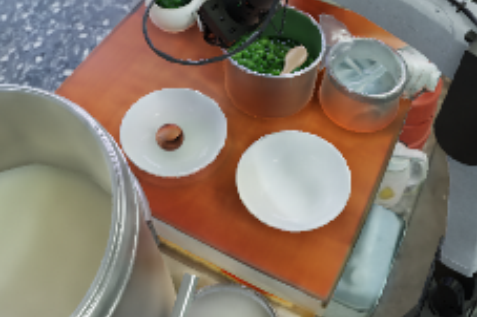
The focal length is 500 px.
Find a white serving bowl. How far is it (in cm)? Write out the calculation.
Position in the image: (188, 112)
Edge pixels: (119, 133), (226, 133)
Size in the image = 226 - 119 = 107 px
Actual size: about 17.4 cm
Depth = focal length * actual size / size in the image = 500 * 17.4 / 107 = 81.3 cm
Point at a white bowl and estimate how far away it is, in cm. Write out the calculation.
Position in the image: (297, 175)
Edge pixels: (235, 180), (350, 180)
Size in the image = 350 - 235 = 115 px
Actual size: about 17.4 cm
Depth = focal length * actual size / size in the image = 500 * 17.4 / 115 = 75.7 cm
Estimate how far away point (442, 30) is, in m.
0.40
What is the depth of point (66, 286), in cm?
60.8
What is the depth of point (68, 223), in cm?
66.6
